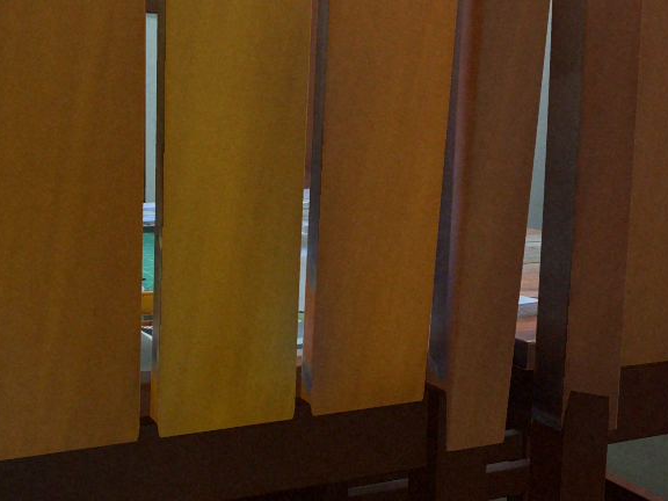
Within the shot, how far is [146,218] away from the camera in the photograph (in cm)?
122.7

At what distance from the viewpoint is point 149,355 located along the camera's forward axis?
0.56 meters

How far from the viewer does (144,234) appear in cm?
116.8

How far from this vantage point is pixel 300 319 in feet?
2.34

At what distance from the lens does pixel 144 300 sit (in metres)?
0.64

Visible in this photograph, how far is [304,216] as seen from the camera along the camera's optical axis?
1.33 metres

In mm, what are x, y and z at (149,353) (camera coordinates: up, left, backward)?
(-59, 106, -565)

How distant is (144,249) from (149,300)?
41.6 cm

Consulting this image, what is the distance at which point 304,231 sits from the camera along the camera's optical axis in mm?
1138

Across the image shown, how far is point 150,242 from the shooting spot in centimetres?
110.3

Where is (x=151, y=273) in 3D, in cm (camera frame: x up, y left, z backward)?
(-2.1, 17.0, -91.2)

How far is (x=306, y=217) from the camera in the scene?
50.77 inches

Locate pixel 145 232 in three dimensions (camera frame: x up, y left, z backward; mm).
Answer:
(22, 226, -1178)
